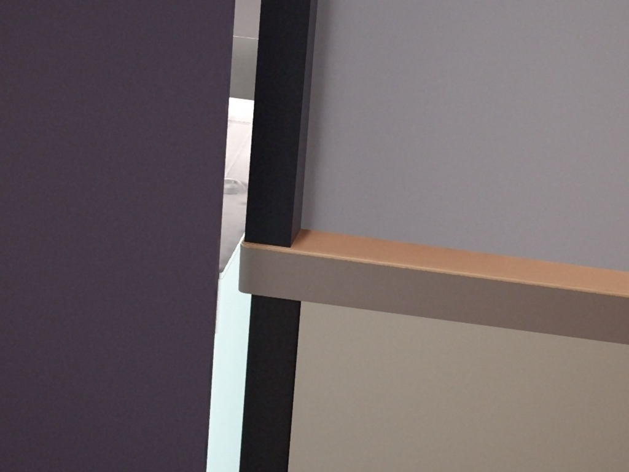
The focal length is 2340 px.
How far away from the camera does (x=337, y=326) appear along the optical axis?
0.546 m

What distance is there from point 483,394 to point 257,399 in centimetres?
5.4

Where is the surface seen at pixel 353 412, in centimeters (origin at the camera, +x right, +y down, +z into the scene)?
(0.9, 4.2, 55.3)

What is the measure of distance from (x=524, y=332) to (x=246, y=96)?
672mm

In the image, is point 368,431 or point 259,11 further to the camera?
point 259,11

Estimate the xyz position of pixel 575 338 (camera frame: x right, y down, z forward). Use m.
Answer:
(0.060, 0.023, 0.537)

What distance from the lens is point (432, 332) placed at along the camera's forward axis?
0.543 meters

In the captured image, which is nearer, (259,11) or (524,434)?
(524,434)

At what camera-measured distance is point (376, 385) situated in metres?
0.550

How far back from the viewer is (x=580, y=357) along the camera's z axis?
21.22 inches

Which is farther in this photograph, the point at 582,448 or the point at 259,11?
the point at 259,11

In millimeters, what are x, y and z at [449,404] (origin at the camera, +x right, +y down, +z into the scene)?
(32, 39, 549)

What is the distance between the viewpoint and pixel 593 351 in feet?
1.764

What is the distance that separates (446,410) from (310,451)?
0.035m

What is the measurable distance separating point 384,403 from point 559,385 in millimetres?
41

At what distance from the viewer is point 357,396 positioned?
21.72 inches

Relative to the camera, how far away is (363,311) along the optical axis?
1.783ft

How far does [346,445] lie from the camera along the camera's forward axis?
21.92 inches

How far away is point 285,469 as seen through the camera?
0.562 m
